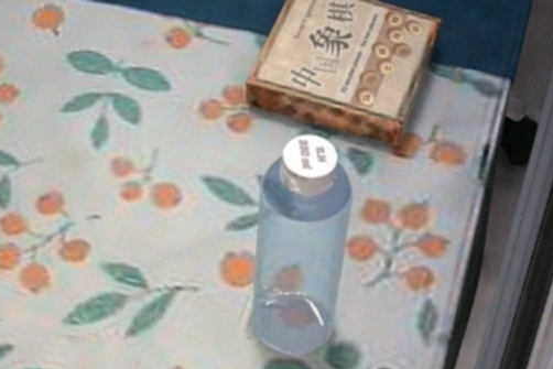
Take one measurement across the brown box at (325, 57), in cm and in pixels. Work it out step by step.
Actual span ≈ 11.4 cm
Edges: (266, 41), (421, 83)
Apparent span = sqrt((421 - 266)^2 + (83 - 41)^2) = 161 px
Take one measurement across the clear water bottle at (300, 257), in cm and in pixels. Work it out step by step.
Actual span ≈ 5.2 cm
Edges: (255, 252), (343, 262)
Apparent span = sqrt((343 - 255)^2 + (262 - 252)^2) = 89 px
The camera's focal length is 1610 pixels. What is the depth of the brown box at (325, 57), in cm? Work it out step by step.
Depth = focal length * actual span / apparent span = 1610 * 11.4 / 161 = 114.0 cm
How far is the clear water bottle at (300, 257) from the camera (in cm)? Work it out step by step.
Depth = focal length * actual span / apparent span = 1610 * 5.2 / 89 = 94.1 cm
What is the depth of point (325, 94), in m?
1.112
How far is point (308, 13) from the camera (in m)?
1.156
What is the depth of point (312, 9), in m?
1.158
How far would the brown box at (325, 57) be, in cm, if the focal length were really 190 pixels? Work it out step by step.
Depth = focal length * actual span / apparent span = 190 * 11.4 / 161 = 13.5 cm
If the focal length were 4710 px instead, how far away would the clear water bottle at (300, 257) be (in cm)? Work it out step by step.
Depth = focal length * actual span / apparent span = 4710 * 5.2 / 89 = 275.2 cm
